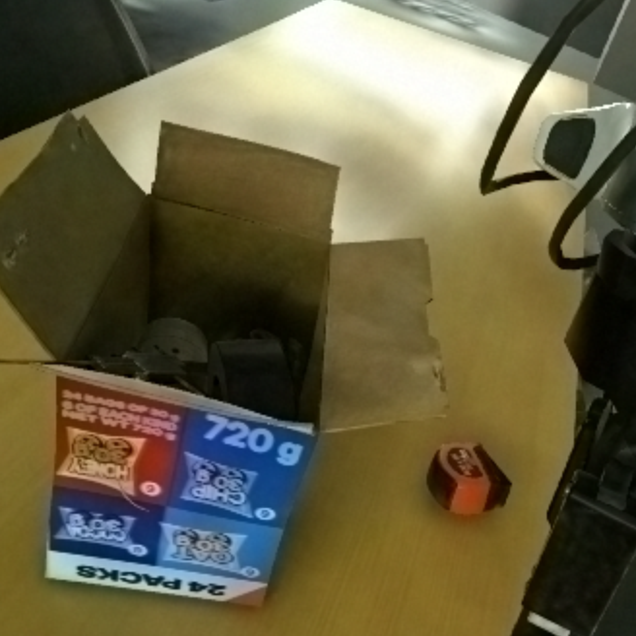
Which one's further back, the surface at (2, 45) or the open snack box at (218, 501)? Reply in plain English.
The farther one is the surface at (2, 45).
If I drew a straight line from the open snack box at (218, 501) to the surface at (142, 629), how long would it be? Reply in plain English.
Looks like 143 millimetres.
distance from camera to the surface at (452, 456)? Reply in plain English.
Maybe 742 millimetres.
I need to know: is the surface at (142, 629) over 1200 millimetres from the camera?
No.
How far is the surface at (12, 229) away from the surface at (280, 450)? Reply in plain English.
approx 213 millimetres
Need the farther of the surface at (280, 450) and the surface at (64, 538) from the camera. Reply in plain English.
The surface at (64, 538) is deeper.
Can you tell how far the surface at (427, 631) is from the camera? Reply in plain English.
About 622 millimetres.
Checking: how far is the surface at (12, 229) from my camera right now? Reply in plain English.
Depth: 485 millimetres.
